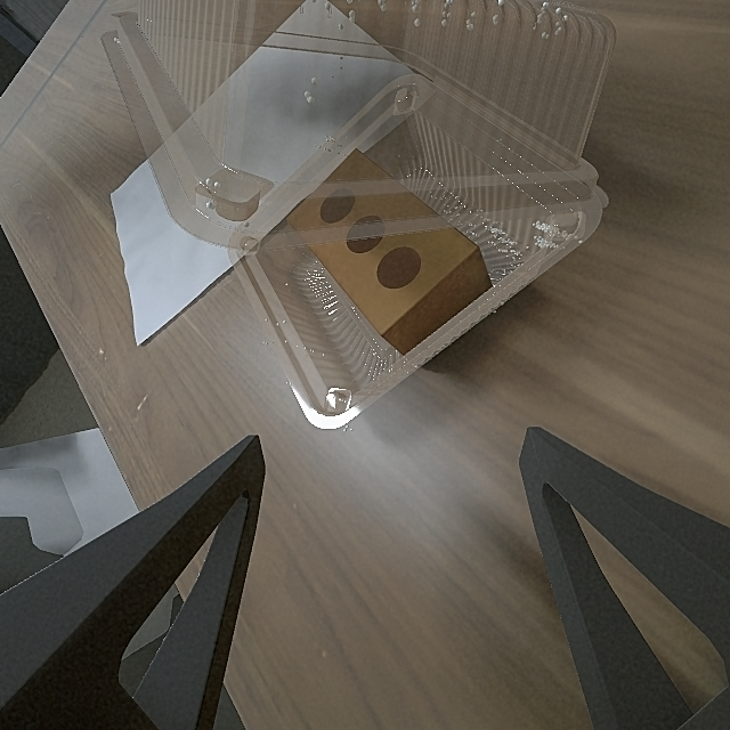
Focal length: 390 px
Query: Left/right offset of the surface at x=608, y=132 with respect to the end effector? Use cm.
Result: 10.9 cm to the right to line up with the surface at x=608, y=132.
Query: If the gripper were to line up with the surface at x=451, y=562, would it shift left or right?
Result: Right, judging by the image.
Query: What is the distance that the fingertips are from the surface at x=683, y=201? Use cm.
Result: Estimated at 16.8 cm.
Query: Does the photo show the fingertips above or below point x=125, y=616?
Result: The fingertips appear above point x=125, y=616 in the photo.
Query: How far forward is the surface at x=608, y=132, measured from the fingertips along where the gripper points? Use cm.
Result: 14.1 cm ahead.
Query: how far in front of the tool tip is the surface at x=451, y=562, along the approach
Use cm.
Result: Roughly 1.4 cm ahead of the tips.
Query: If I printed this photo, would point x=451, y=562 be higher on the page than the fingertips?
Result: No.
